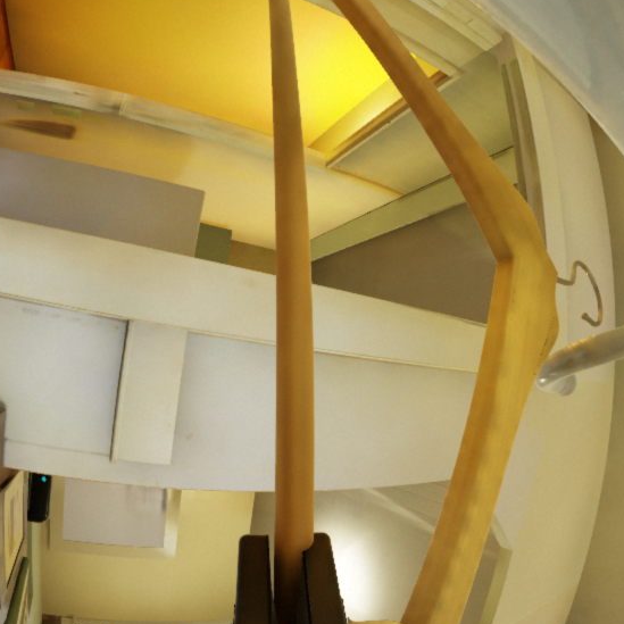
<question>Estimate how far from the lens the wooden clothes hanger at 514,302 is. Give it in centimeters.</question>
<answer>15.7 cm</answer>
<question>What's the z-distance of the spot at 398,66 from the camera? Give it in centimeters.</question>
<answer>17.2 cm</answer>
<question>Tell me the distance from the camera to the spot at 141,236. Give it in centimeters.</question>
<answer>165.1 cm</answer>
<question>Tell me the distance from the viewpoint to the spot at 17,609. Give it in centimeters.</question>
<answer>38.5 cm</answer>
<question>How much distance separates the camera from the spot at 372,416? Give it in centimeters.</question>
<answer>61.5 cm</answer>
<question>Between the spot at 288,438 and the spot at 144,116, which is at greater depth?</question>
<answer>The spot at 144,116</answer>
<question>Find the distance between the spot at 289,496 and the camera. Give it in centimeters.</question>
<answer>8.6 cm</answer>
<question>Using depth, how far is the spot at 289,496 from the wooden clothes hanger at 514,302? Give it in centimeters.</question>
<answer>11.9 cm</answer>
